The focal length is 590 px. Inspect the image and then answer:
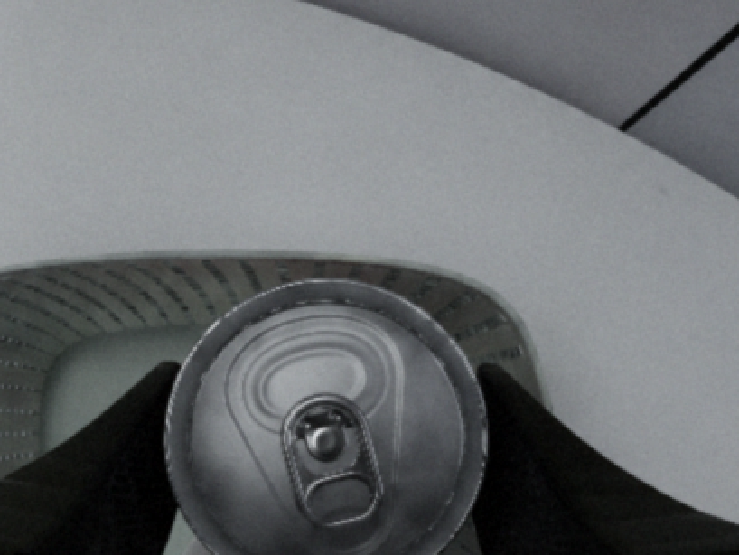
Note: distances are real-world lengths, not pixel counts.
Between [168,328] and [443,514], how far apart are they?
18.0cm

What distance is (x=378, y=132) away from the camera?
27.1 cm

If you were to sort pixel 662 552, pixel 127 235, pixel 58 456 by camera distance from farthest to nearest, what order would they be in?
pixel 127 235 > pixel 58 456 > pixel 662 552

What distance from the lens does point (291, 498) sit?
0.298 feet

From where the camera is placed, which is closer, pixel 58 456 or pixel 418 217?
pixel 58 456

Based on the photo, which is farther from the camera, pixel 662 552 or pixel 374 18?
pixel 374 18

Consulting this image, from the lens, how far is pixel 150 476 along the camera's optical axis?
0.299 ft

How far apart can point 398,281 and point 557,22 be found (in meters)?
0.15

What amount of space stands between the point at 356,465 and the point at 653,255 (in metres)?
0.23

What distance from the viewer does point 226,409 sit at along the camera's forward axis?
0.09 meters

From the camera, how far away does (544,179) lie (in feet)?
0.90

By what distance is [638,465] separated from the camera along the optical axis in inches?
9.95

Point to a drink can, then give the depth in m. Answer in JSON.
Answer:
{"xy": [367, 423], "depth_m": 0.093}

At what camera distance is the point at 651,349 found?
10.36 inches

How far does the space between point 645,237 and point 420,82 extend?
0.14 metres

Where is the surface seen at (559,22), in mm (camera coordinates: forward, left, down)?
(235, -85, -113)

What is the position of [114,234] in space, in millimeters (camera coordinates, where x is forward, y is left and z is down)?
(254, 118, -22)

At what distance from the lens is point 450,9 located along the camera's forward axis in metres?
0.26
